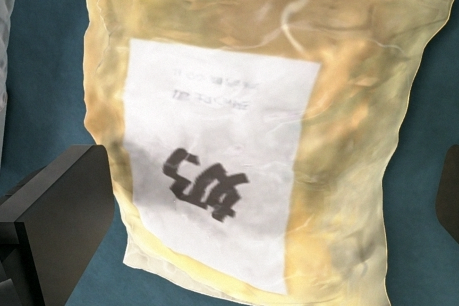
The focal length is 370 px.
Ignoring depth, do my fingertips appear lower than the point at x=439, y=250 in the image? No.
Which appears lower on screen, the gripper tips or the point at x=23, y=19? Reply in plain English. The gripper tips are lower in the image.
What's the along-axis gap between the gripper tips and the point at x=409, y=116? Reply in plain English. 1 centimeter forward.
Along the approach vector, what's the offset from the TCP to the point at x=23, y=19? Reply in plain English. 7 centimeters from the fingertips.
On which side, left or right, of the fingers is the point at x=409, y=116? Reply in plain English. Should be right.
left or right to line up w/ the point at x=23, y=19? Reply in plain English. Confirmed: left.
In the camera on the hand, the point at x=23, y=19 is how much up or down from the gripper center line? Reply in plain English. That's 4 centimeters up, gripper frame.
